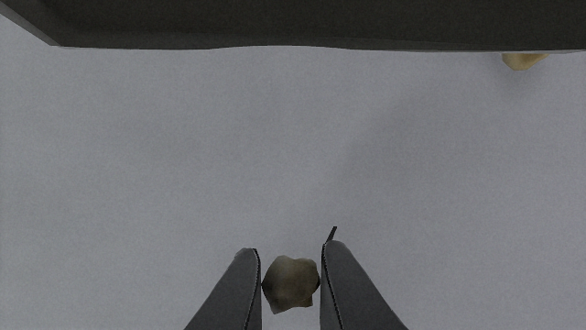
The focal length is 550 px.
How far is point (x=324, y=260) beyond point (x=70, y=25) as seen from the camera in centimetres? 7.9cm
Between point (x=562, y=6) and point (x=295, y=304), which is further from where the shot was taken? point (x=295, y=304)
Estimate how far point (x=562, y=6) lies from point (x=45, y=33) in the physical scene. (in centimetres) 1.7cm
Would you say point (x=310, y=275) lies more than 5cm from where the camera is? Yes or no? yes
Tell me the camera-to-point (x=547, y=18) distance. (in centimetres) 1.8cm
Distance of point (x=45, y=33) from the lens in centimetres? 1.7cm
